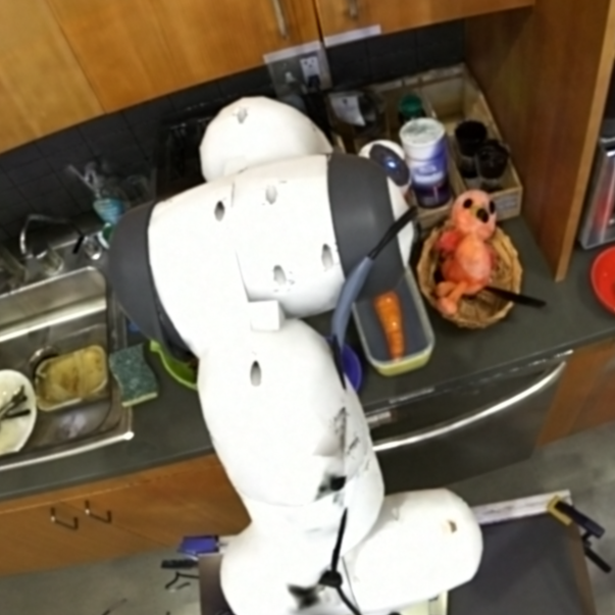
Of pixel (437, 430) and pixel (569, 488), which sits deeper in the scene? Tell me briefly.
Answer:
That's pixel (569, 488).
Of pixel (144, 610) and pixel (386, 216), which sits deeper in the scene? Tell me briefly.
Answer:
That's pixel (144, 610).
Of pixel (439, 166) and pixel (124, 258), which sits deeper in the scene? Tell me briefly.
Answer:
That's pixel (439, 166).
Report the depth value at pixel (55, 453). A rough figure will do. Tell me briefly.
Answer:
111 centimetres or so.
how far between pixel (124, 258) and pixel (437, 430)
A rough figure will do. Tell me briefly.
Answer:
~78 centimetres
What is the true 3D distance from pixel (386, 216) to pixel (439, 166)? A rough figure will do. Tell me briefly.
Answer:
roughly 73 centimetres
